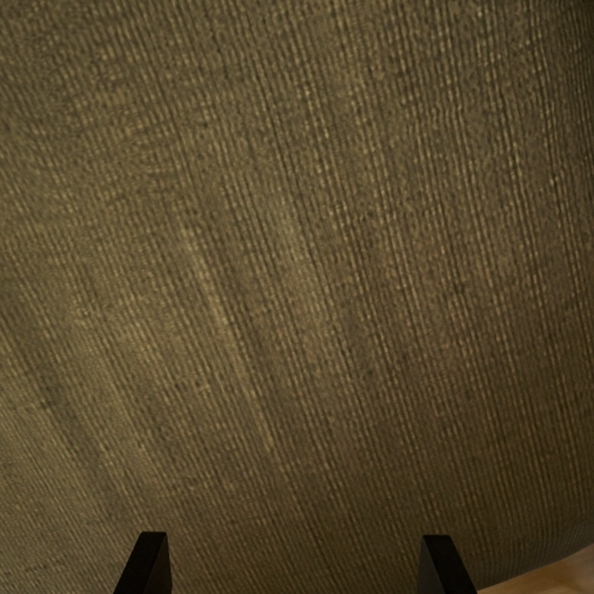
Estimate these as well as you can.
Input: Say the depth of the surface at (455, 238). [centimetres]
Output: 20.3 centimetres.
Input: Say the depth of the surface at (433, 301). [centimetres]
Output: 20.8 centimetres.
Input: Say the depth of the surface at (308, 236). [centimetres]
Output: 19.3 centimetres.
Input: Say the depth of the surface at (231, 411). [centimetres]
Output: 21.9 centimetres.
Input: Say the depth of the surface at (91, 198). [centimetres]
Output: 19.3 centimetres.
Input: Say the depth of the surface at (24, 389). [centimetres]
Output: 21.5 centimetres.
